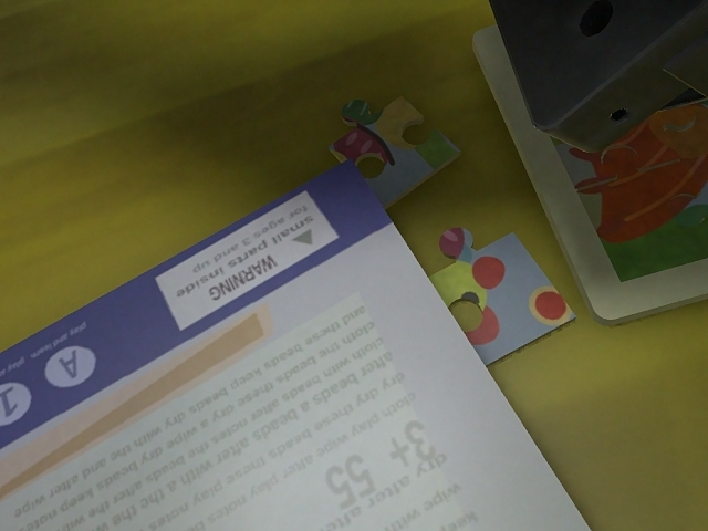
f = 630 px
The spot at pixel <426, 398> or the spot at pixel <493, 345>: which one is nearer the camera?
spot at pixel <426, 398>

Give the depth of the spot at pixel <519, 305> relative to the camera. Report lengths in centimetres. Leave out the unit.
17

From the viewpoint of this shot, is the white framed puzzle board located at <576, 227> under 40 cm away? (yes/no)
yes

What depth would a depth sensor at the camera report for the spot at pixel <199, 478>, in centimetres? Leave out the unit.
14

